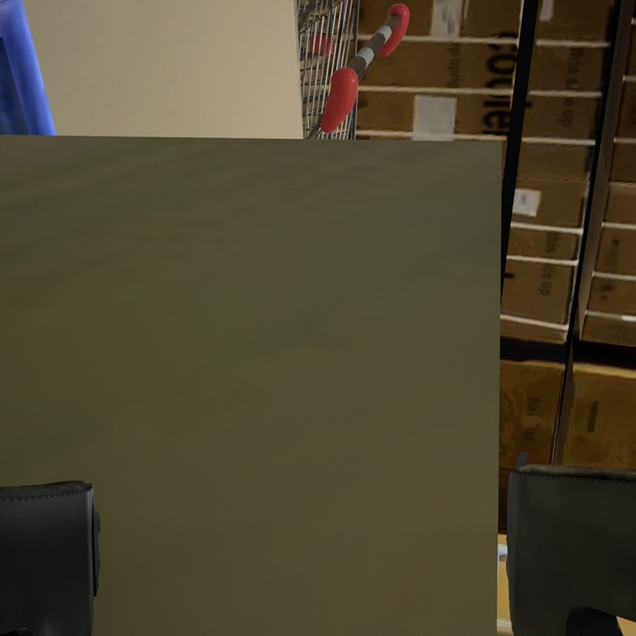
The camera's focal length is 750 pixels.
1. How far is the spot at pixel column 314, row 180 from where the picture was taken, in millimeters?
169 millimeters
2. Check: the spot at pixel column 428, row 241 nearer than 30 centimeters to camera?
yes
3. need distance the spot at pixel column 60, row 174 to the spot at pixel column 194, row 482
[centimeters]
11.6 centimeters
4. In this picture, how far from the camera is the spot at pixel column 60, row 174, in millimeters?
182 millimeters
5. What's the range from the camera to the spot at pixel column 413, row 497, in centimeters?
8.7 centimeters
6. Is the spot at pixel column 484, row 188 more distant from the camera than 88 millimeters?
yes
